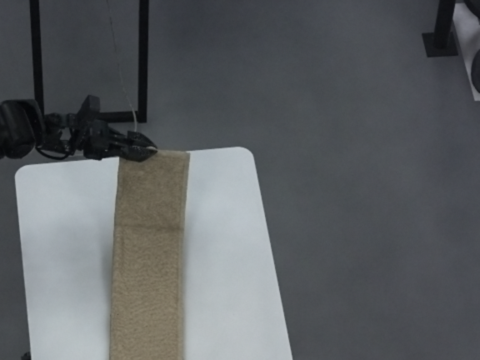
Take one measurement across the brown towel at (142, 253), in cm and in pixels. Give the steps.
True span ~ 16.6 cm
Edge pixels: (112, 252), (182, 255)
Apparent span = sqrt((182 - 112)**2 + (255 - 252)**2) = 70 px
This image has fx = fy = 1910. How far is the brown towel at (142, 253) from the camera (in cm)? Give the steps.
Distance from the camera = focal length * true span / apparent span = 1910 * 16.6 / 70 = 452.9 cm
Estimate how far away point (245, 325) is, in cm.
444.3
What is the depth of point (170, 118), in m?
5.86
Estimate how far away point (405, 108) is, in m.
5.90
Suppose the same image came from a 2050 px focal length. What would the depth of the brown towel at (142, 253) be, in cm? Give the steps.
Distance from the camera = focal length * true span / apparent span = 2050 * 16.6 / 70 = 486.1 cm
